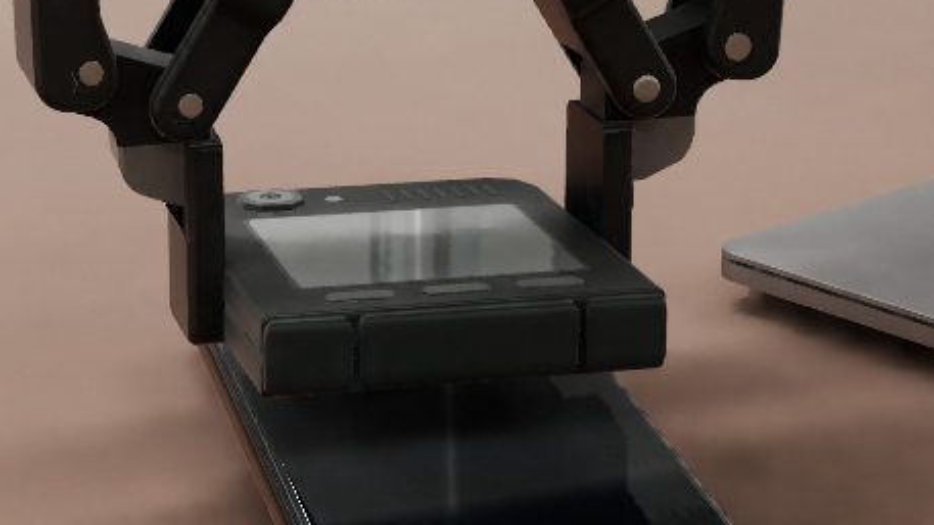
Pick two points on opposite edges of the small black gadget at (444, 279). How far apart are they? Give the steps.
Real size ~ 7.4 cm
Endpoints: (222, 297), (635, 265)
Size in pixels = sqrt((635 - 222)**2 + (297 - 265)**2) = 414 px
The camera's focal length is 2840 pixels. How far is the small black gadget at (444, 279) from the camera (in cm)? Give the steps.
Depth = focal length * real size / size in pixels = 2840 * 7.4 / 414 = 50.8 cm
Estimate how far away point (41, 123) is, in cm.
76.5
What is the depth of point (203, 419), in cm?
55.4
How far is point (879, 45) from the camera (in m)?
0.846
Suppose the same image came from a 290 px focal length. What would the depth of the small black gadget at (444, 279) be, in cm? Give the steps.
Depth = focal length * real size / size in pixels = 290 * 7.4 / 414 = 5.2 cm
